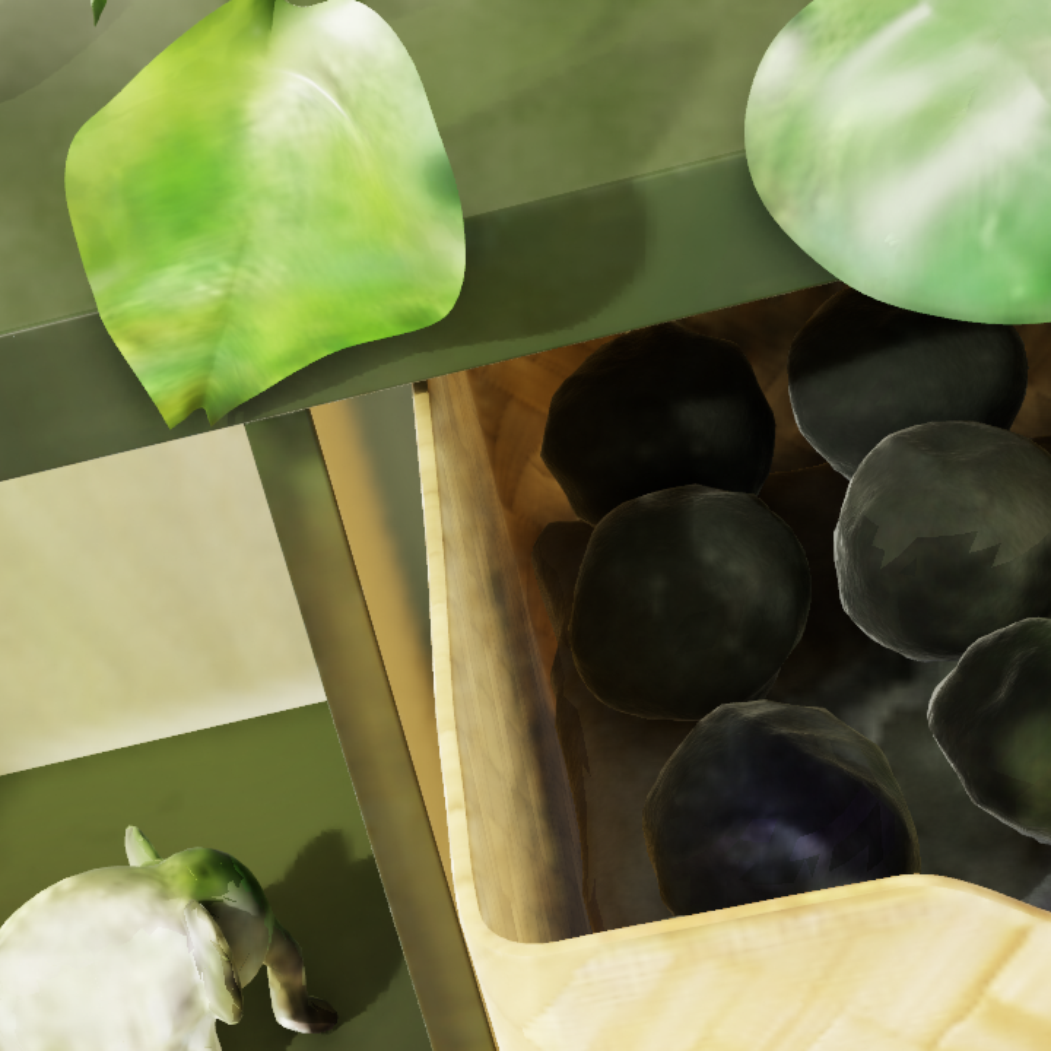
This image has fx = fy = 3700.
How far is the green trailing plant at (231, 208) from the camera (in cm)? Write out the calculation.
Actual size ≈ 8.5 cm
Edges: (86, 275), (433, 115)
Apparent size = √((433 - 86)² + (275 - 115)²) = 382 px
Distance = focal length · actual size / apparent size = 3700 · 8.5 / 382 = 82.3 cm
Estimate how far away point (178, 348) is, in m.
0.820
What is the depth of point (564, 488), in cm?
97.3
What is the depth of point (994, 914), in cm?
68.8
